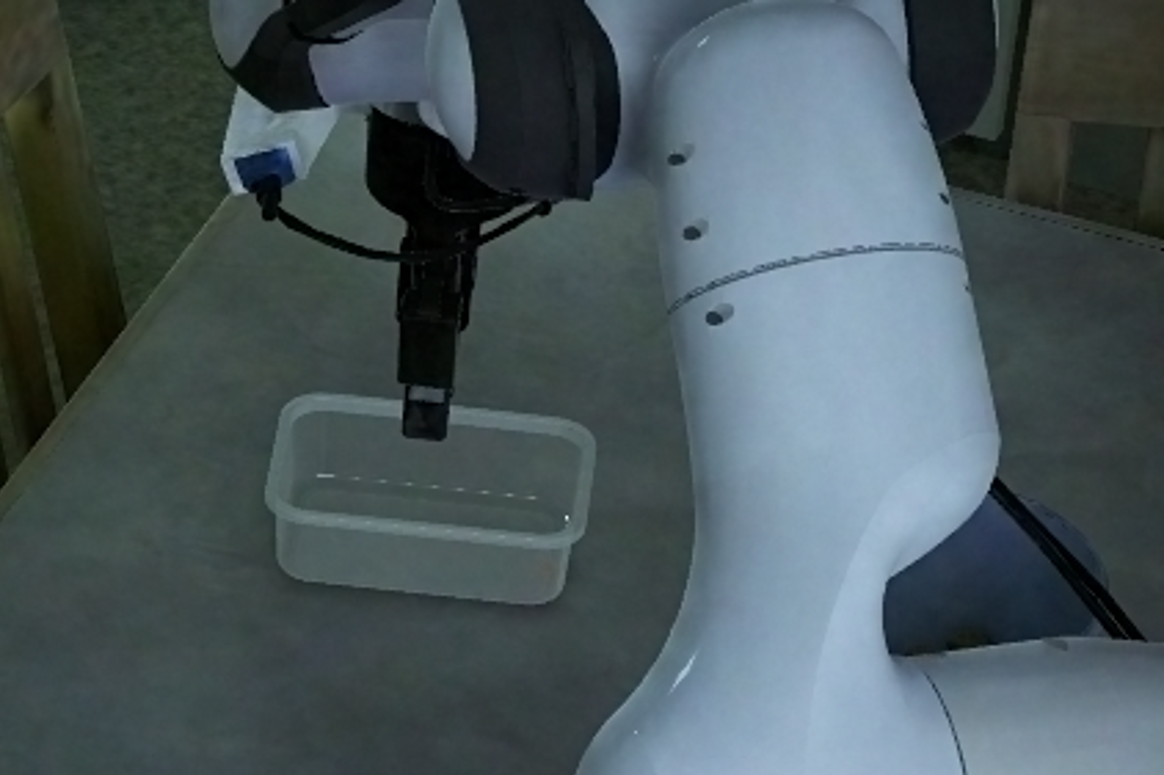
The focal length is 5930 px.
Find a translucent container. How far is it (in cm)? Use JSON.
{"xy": [522, 481], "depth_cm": 288.9}
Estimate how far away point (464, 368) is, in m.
2.987
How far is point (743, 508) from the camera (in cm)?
211.0
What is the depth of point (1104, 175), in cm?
452.9
